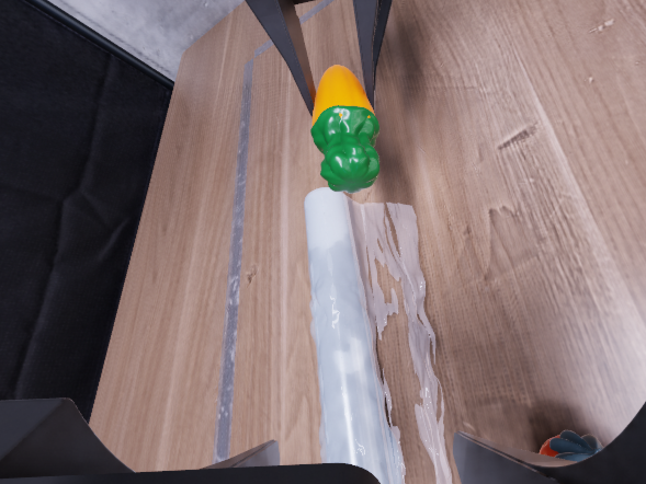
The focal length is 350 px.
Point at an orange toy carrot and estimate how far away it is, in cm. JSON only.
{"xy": [335, 111], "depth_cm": 19.0}
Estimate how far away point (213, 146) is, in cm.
56.8
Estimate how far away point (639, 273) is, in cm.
21.4
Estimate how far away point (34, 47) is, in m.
0.603
